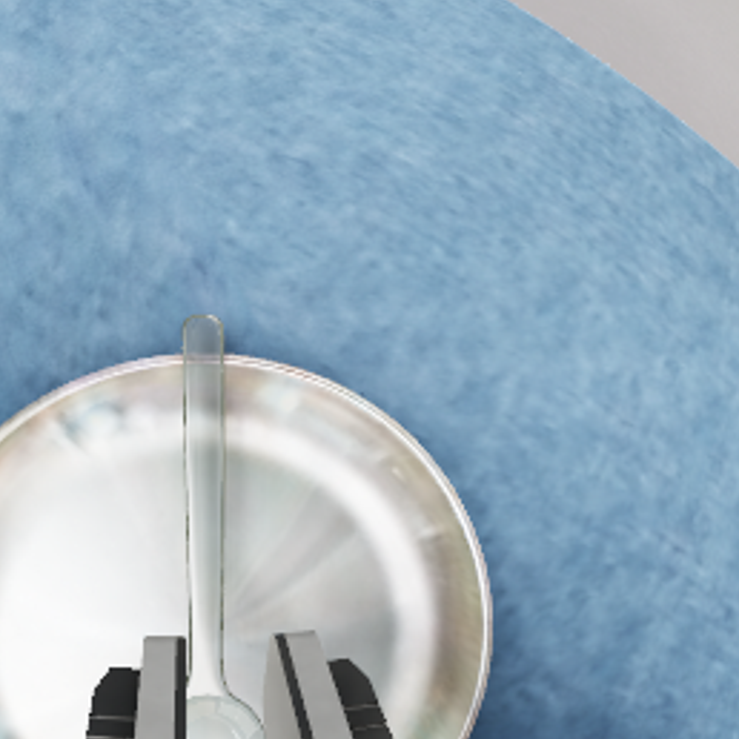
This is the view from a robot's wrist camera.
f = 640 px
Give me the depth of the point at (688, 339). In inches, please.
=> Along the camera's viewing axis, the point at (688, 339) is 8.5 inches out.
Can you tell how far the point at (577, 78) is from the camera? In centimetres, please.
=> The point at (577, 78) is at a depth of 24.2 centimetres.
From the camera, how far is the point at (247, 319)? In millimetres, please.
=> Seen from the camera, the point at (247, 319) lies at a depth of 171 millimetres.
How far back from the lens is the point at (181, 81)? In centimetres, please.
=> In this image, the depth of the point at (181, 81) is roughly 18.8 centimetres.
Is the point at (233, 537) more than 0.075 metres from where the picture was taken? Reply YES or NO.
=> YES
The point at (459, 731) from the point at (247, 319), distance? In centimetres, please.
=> In the real scene, the point at (459, 731) and the point at (247, 319) are separated by 12.2 centimetres, point to point.
